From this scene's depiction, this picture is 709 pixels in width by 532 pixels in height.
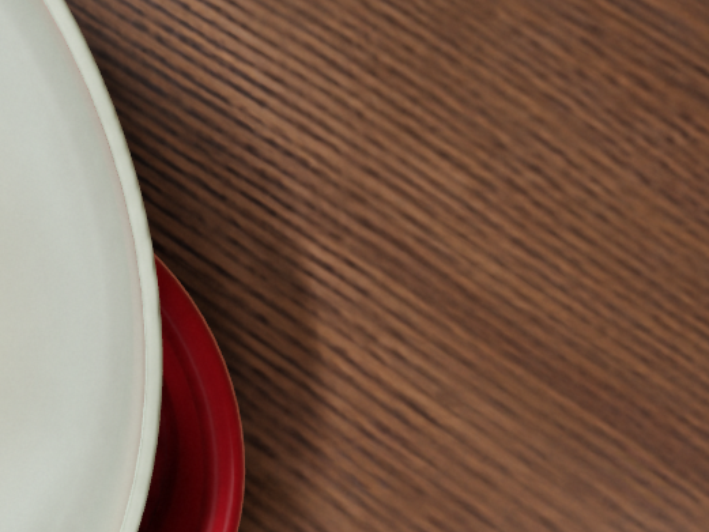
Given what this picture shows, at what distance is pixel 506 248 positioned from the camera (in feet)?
0.554

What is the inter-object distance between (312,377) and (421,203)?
1.37 inches

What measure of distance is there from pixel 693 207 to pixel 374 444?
0.209 ft

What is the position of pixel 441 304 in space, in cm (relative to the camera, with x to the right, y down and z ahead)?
(1.4, 0.7, 16.9)

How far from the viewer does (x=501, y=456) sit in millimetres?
170

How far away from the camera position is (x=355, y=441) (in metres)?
0.171

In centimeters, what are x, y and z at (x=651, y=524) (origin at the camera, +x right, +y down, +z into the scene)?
(4.9, 4.4, 17.1)

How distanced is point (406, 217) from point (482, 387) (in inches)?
1.25

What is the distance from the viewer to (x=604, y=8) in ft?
0.547

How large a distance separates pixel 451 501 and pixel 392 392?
0.071ft

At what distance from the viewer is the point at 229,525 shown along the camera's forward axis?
152 mm

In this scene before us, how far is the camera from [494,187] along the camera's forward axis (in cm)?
16.8

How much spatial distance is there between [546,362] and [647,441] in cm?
2.1

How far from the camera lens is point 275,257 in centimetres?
16.9

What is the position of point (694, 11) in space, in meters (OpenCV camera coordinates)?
(0.052, -0.039, 0.167)

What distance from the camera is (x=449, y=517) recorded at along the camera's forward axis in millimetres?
171

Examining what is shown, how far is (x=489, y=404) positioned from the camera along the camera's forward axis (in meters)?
0.170

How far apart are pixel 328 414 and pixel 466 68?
6.2cm
